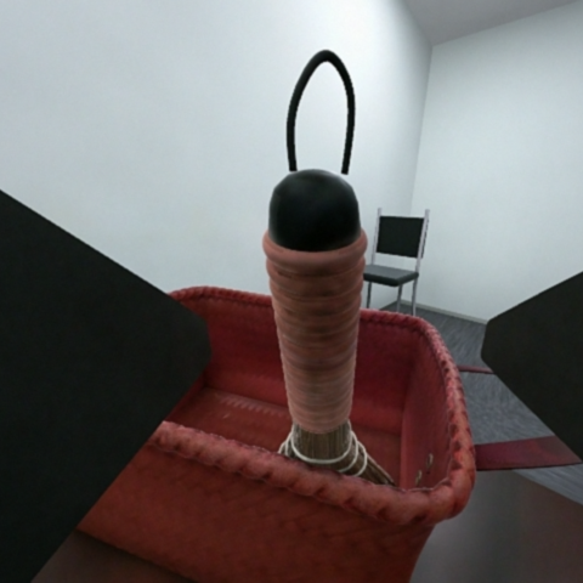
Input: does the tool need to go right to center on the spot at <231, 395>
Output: no
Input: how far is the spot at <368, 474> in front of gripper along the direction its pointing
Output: 4.8 cm
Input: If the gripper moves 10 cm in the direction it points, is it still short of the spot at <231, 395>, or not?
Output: yes
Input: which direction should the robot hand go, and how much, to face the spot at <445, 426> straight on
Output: right 7.8 cm, then down 11.9 cm
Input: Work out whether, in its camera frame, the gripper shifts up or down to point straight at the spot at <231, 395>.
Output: down
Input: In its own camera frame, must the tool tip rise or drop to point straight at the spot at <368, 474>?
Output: down
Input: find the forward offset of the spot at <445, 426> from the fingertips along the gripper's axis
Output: 8.5 cm
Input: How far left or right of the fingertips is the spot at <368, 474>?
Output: right 1.8 cm
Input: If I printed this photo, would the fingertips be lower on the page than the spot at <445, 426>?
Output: no
